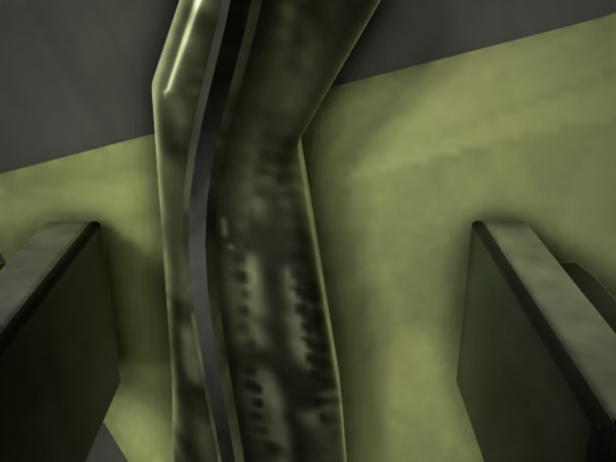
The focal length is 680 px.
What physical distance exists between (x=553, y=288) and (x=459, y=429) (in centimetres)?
3.9

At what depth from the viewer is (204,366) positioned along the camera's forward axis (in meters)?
0.073

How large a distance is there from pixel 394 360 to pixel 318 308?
0.062 ft

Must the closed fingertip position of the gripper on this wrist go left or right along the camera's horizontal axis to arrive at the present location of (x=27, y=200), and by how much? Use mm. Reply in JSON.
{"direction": "left", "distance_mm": 29}

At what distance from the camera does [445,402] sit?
0.296ft

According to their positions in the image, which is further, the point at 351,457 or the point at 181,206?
the point at 351,457

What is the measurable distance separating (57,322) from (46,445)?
1.1 cm

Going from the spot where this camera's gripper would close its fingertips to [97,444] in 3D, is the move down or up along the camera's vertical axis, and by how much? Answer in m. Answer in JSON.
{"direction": "down", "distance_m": 0.023}

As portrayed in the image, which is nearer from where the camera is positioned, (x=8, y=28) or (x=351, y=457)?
(x=8, y=28)

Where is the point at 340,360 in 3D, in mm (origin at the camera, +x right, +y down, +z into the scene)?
(4, 17, 87)

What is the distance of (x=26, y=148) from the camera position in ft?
0.243

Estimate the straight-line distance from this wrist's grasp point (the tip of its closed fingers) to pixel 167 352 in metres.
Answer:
0.018

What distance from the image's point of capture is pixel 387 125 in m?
0.071

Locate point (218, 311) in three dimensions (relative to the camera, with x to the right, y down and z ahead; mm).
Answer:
(-9, 8, 70)

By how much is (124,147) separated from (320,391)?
0.116 feet

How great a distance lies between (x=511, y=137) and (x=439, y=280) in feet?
0.063

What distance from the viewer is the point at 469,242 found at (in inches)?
3.06

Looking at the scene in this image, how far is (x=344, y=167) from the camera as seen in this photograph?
0.239ft

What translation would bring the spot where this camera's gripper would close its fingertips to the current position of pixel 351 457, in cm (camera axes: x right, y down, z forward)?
(0.9, 2.5, 1.2)

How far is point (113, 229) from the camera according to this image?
77 mm

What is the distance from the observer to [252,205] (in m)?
0.066

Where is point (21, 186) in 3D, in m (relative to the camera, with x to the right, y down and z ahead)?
(-0.032, -0.005, 0.076)

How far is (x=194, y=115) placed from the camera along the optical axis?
6.1 cm

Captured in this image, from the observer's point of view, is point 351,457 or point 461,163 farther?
point 351,457

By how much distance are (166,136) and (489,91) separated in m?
0.033
